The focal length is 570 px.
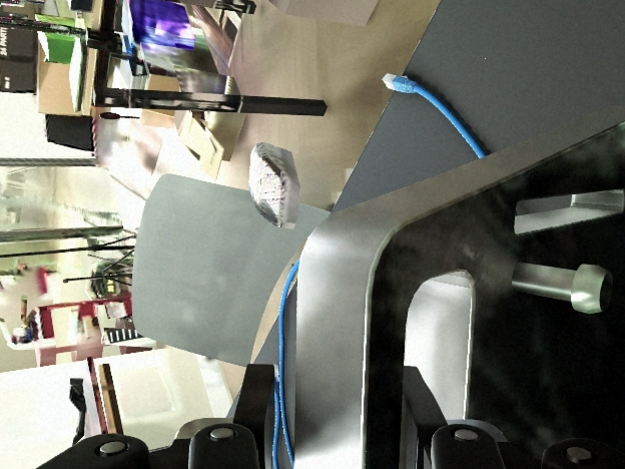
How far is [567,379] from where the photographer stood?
0.678ft

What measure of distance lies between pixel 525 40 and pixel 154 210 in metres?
0.793

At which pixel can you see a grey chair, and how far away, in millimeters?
[231,263], 1142 millimeters

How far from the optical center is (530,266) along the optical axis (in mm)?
161

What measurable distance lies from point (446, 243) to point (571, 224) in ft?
0.262

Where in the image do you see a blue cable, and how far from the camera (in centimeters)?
(281, 402), 75.7 centimeters

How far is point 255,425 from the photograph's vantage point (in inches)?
4.49

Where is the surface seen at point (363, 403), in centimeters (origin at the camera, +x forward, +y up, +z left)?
(11.8, -3.5, -1.0)

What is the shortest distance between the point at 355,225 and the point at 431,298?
0.143ft

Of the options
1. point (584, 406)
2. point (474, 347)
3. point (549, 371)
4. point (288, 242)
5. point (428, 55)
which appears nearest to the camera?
point (474, 347)

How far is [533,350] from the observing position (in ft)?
0.591

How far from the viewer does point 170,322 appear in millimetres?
1222

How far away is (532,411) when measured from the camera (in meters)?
0.186

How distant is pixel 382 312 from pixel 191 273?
1076 millimetres

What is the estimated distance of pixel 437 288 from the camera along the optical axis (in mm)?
154

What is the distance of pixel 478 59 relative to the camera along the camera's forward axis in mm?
442

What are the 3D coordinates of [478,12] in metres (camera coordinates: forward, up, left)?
(0.439, 0.169, -0.126)

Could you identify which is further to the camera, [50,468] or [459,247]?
[459,247]

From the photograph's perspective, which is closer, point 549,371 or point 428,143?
point 549,371
